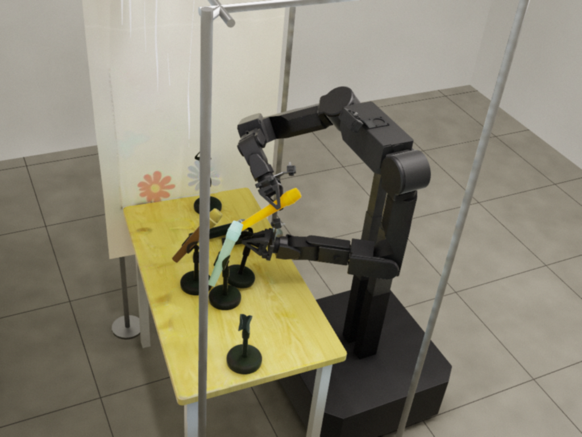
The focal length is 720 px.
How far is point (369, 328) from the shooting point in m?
2.82

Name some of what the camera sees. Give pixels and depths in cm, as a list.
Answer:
- teal microphone (235, 225): 228.1 cm
- black microphone stand (246, 278): 247.2 cm
- brown microphone (179, 256): 233.1 cm
- yellow microphone (270, 209): 234.1 cm

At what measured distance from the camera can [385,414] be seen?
2.80 meters

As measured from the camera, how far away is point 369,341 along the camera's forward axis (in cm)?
287.1

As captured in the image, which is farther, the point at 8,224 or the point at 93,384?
the point at 8,224

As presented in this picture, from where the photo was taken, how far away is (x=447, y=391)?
313.6 centimetres

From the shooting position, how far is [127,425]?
286.5 centimetres

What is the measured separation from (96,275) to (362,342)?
142.2cm

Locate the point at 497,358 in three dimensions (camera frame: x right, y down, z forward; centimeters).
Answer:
(95.2, 64.4, 331.7)

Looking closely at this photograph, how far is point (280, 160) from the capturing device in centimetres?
299.7

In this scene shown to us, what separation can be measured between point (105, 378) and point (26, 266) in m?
0.84

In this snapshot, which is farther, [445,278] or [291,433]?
[291,433]

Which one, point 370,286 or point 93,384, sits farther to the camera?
point 93,384

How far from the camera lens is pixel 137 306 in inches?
133.34

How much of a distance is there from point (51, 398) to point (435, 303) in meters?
1.69

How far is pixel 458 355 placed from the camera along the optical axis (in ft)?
10.86

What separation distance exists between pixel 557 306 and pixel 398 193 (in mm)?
1875

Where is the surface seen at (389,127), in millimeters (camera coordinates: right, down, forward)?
(312, -286, 2269)
